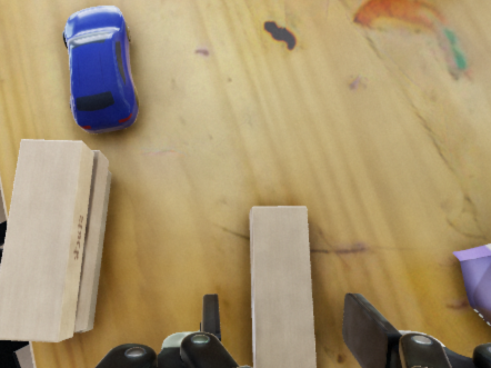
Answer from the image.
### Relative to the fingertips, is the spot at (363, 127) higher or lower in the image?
Higher.

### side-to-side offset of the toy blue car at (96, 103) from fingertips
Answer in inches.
3.3 in left.

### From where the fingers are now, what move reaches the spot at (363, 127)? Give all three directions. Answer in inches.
2.0 in right / 3.1 in up / 1.8 in forward.

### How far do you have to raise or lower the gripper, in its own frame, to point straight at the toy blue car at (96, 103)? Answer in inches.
3.5 in up.

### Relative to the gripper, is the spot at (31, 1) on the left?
Yes.

